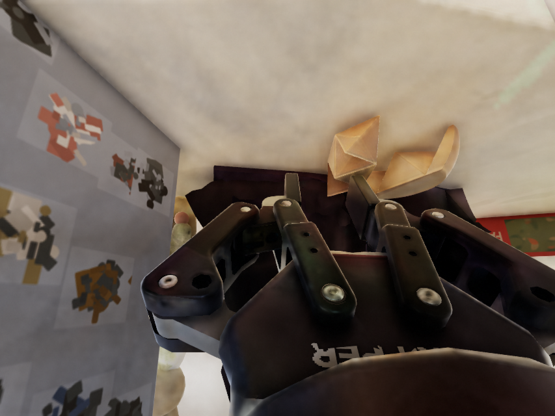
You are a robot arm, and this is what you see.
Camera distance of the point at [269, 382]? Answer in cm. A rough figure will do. It's 6cm away.
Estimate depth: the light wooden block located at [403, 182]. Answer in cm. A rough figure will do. 17cm or so.
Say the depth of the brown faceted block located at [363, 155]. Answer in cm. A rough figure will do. About 14cm.
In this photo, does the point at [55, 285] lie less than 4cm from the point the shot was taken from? no
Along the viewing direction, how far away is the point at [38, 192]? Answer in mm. 85mm, roughly.
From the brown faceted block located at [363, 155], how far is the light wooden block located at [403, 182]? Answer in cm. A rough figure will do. roughly 4cm
